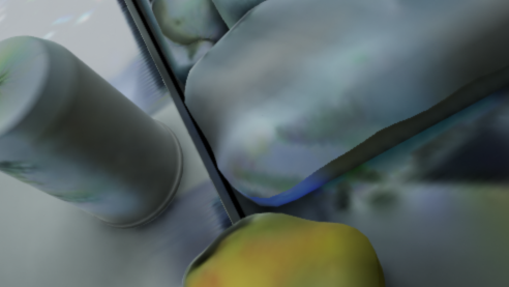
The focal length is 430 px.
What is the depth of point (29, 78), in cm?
25.1
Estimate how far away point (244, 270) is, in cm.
25.9
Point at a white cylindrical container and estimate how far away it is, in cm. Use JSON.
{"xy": [96, 132], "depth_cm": 27.6}
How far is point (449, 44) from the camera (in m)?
0.307
